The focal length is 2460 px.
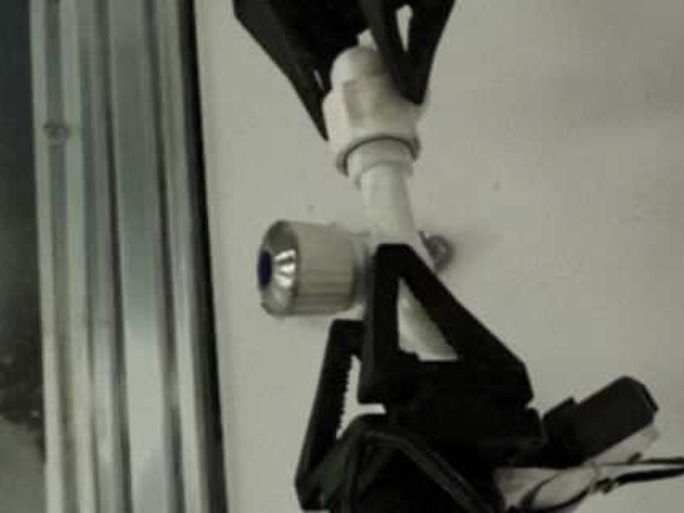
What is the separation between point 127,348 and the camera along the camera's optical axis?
136.0 cm

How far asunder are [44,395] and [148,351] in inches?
2.51

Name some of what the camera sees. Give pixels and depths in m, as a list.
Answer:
- white plastic water faucet (287, 265): 0.987 m
- white pipe elbow (366, 111): 1.042 m

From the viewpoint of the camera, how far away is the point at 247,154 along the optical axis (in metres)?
1.395

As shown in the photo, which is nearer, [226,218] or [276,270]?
[276,270]

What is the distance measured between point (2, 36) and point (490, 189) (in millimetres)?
316

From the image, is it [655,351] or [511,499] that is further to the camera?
[655,351]

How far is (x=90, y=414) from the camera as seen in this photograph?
135.2cm

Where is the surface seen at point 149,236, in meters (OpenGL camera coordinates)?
(-0.108, 0.011, -1.380)

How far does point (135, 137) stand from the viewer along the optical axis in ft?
4.606

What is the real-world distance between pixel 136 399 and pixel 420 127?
0.218 metres

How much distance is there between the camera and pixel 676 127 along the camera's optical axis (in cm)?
133.1

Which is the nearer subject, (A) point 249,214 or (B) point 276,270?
(B) point 276,270

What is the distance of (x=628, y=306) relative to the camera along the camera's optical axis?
4.277ft

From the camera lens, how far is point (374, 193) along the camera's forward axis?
3.395 ft

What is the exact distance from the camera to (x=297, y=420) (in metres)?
1.332

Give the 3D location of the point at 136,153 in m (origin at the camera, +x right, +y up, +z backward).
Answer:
(-0.117, 0.059, -1.400)
